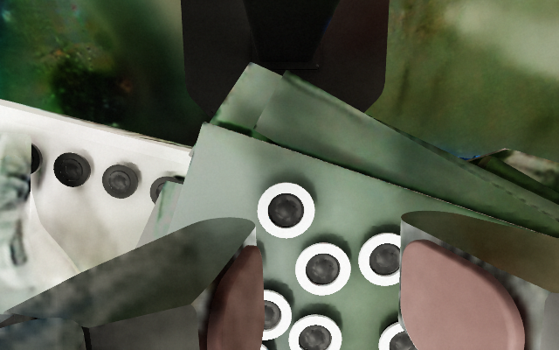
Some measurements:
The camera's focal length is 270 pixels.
I need to know if the black disc located at (x=78, y=166) is closer than 12 centimeters to the camera. (Y/N) Answer: N
Say the depth of point (x=228, y=166). Tell me briefly. Answer: Depth: 13.1 centimeters.
What's the 3D distance point (x=215, y=193) to the black disc located at (x=78, y=166)? Tell me briefly. Answer: Just about 12.4 centimeters.
For point (x=385, y=241) and point (x=21, y=277), whose distance to the camera is larger? Answer in a sentence. Answer: It would be point (x=21, y=277).
